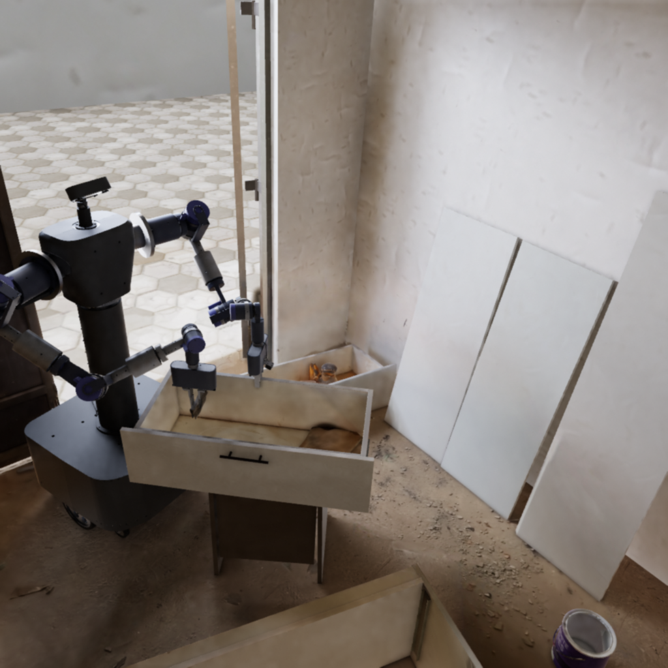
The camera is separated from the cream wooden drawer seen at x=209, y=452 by 2.04 metres.
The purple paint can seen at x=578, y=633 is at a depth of 2.30 metres.
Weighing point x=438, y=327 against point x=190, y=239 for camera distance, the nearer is point x=190, y=239.
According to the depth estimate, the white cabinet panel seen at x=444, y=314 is 2.95 metres from the camera.
